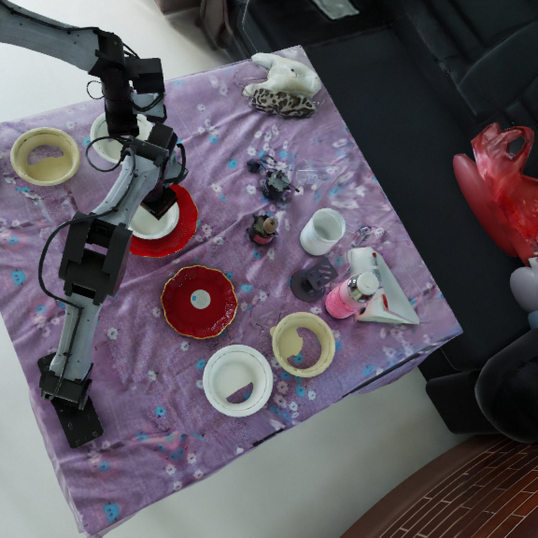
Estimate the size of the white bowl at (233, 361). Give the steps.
Physical size ≈ 15.4 cm
Edges: (237, 344), (237, 416)
Size in the image = 416 − 344 = 72 px
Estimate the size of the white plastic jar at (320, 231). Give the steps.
Physical size ≈ 12.8 cm
Edges: (304, 249), (339, 213)
Size in the image = √((339 − 304)² + (249 − 213)²) = 50 px
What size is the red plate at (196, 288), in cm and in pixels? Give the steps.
Physical size ≈ 17.2 cm
Edges: (174, 274), (224, 329)
Size in the image = √((224 − 174)² + (329 − 274)²) = 74 px
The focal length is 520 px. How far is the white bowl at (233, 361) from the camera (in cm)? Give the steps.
Distance from the camera = focal length × physical size / size in the image = 520 × 15.4 / 72 = 111.2 cm
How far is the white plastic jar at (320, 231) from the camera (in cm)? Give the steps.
Distance from the camera = focal length × physical size / size in the image = 520 × 12.8 / 50 = 133.1 cm
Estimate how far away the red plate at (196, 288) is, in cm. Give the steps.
Distance from the camera = focal length × physical size / size in the image = 520 × 17.2 / 74 = 120.9 cm
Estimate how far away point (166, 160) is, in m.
0.963
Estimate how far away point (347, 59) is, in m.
1.994
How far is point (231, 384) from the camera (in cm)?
117.7
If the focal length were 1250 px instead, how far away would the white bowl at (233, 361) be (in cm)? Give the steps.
Distance from the camera = focal length × physical size / size in the image = 1250 × 15.4 / 72 = 267.4 cm
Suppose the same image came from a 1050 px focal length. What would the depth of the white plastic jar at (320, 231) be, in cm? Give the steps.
Distance from the camera = focal length × physical size / size in the image = 1050 × 12.8 / 50 = 268.8 cm
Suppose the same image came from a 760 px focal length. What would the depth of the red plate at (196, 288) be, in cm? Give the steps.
Distance from the camera = focal length × physical size / size in the image = 760 × 17.2 / 74 = 176.6 cm
